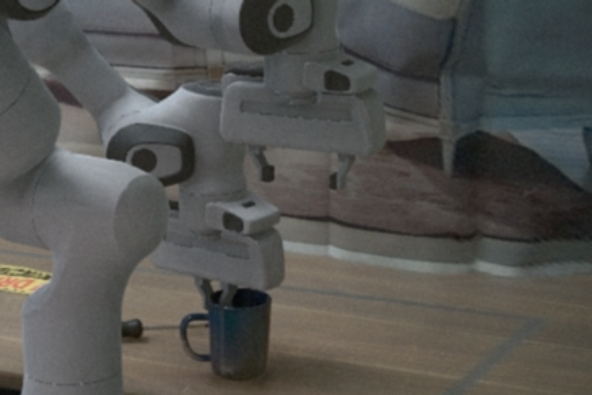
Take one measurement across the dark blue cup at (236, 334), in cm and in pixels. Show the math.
Actual size ≈ 11.5 cm
Opposite edges: (180, 334), (269, 334)
Size in pixels = 269 − 180 = 89 px
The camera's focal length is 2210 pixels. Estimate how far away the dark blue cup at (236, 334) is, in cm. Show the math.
Distance from the camera = focal length × actual size / size in pixels = 2210 × 11.5 / 89 = 285.6 cm
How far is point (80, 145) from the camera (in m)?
3.44
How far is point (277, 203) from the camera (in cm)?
339.0
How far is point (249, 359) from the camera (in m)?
2.83
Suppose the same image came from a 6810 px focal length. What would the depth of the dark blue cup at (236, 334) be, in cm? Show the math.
Distance from the camera = focal length × actual size / size in pixels = 6810 × 11.5 / 89 = 879.9 cm
